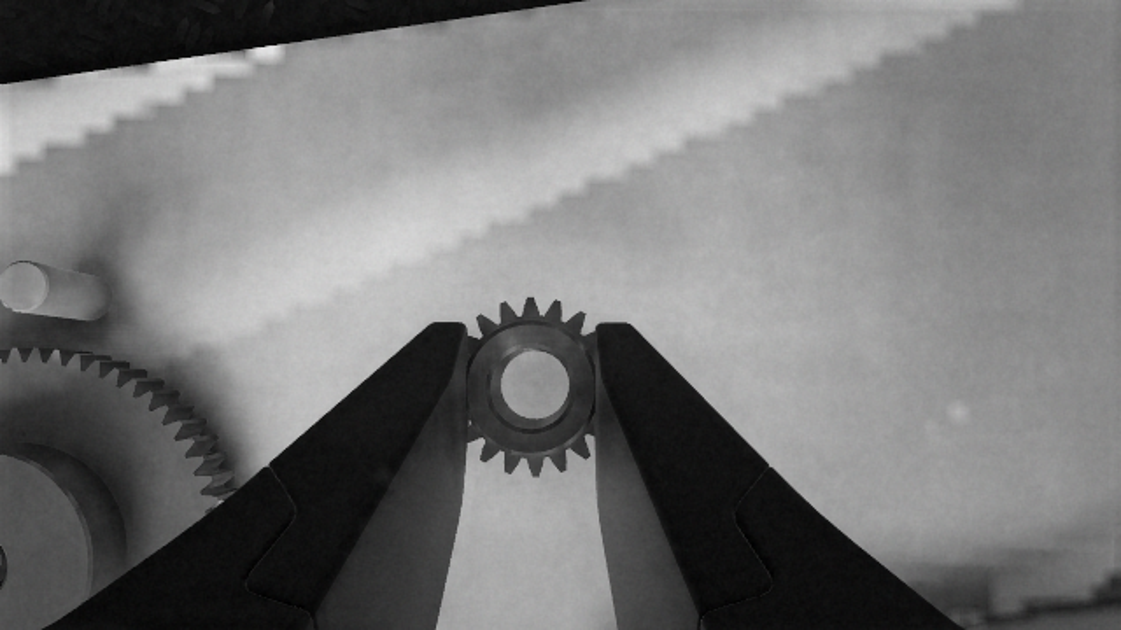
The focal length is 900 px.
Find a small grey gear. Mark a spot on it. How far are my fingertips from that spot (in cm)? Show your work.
Where the fingertips would meet: at (521, 361), depth ≈ 10.8 cm
Small grey gear: at (570, 340), depth ≈ 10.3 cm
Ahead = object depth − fingertip depth = 10.3 − 10.8 = -0.5 cm
Right of the fingertips ≈ 0.6 cm
Down from the fingertips ≈ -0.3 cm
Total distance = √(ahead² + right² + down²) = √((-0.5)² + 0.6² + (-0.3)²) = 0.8 cm
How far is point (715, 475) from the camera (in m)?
0.072
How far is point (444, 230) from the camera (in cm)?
15.0
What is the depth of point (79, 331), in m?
0.149
